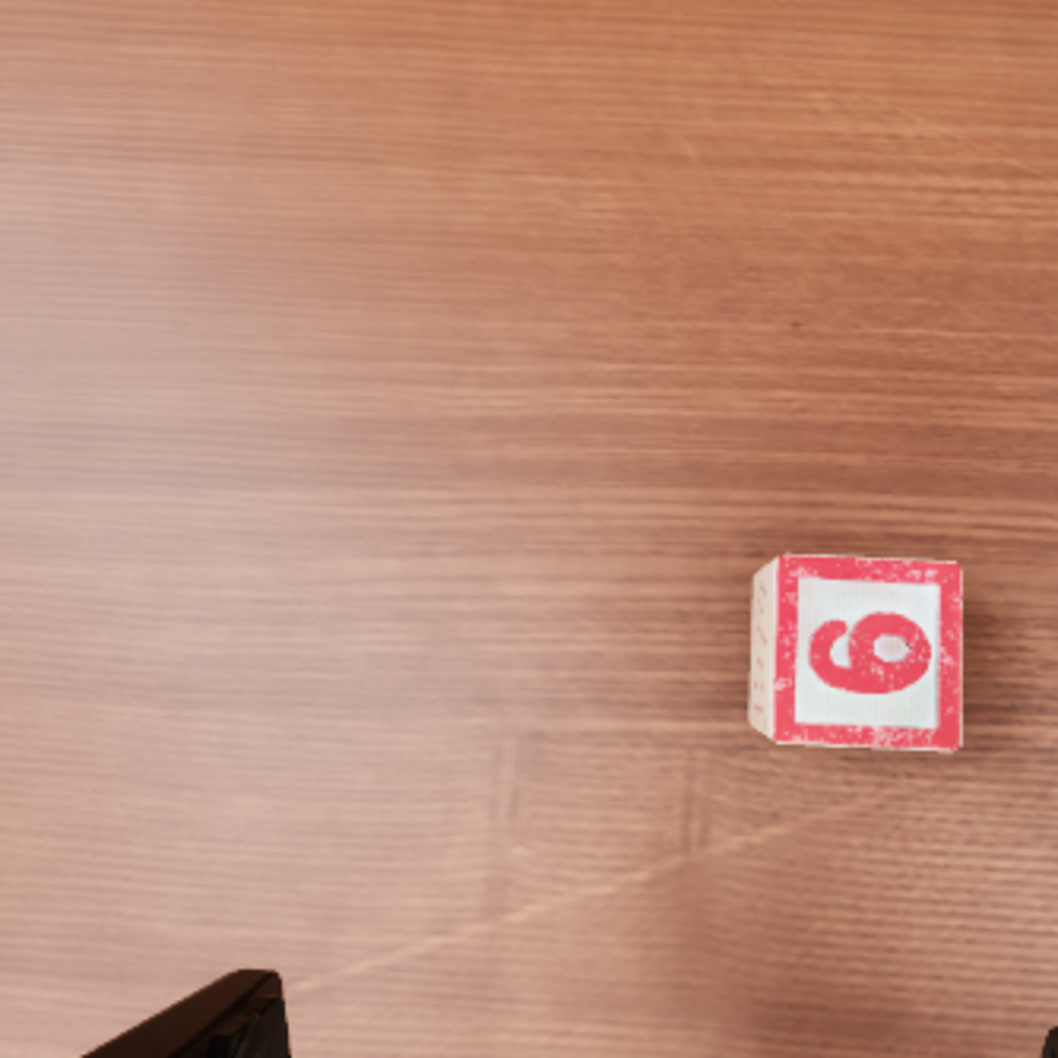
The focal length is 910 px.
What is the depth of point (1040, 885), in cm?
16.7
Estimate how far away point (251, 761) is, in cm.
17.1
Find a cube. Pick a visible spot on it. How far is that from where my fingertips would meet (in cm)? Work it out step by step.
Where the fingertips would meet: at (664, 1041), depth ≈ 8.6 cm
Cube: at (869, 673), depth ≈ 14.2 cm
Ahead = object depth - fingertip depth = 14.2 - 8.6 = 5.6 cm
Right of the fingertips ≈ 3.4 cm
Down from the fingertips ≈ -2.7 cm
Straight-line distance = √(ahead² + right² + down²) = √(5.6² + 3.4² + (-2.7)²) = 7.1 cm
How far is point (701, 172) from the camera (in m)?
0.183
